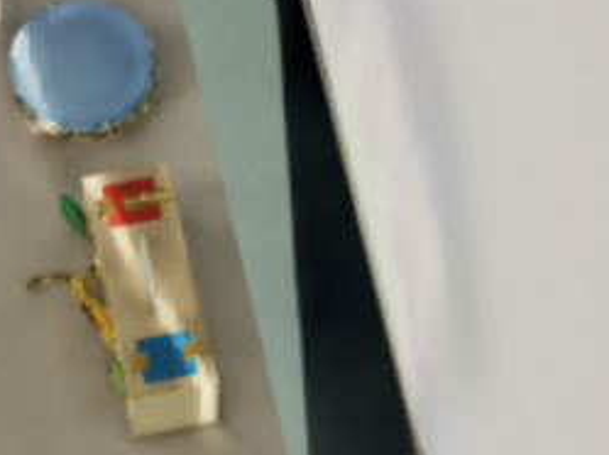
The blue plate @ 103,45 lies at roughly 3.71 m from the camera.
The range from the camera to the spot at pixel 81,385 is 3.55 m.
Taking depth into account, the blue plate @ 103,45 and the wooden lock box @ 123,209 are 0.30 m apart.
